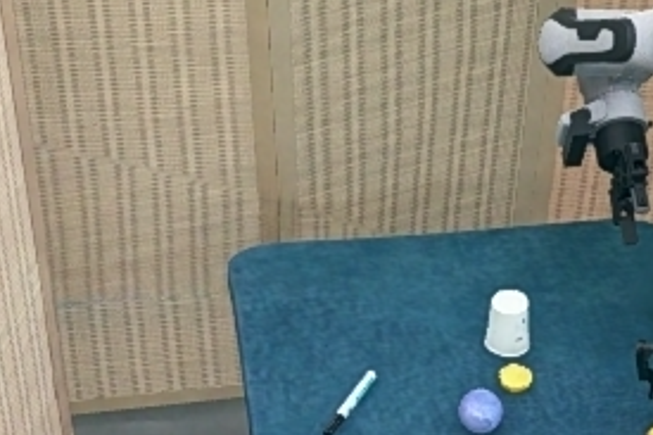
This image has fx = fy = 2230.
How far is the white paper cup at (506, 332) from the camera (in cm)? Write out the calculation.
Real span: about 9.9 cm
Edge pixels: (506, 290), (506, 356)
Apparent span = 356 - 290 = 66 px
Distance = focal length * real span / apparent span = 2230 * 9.9 / 66 = 334.5 cm
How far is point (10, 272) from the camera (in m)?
3.241
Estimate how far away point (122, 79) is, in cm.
375.4
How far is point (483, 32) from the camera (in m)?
3.861
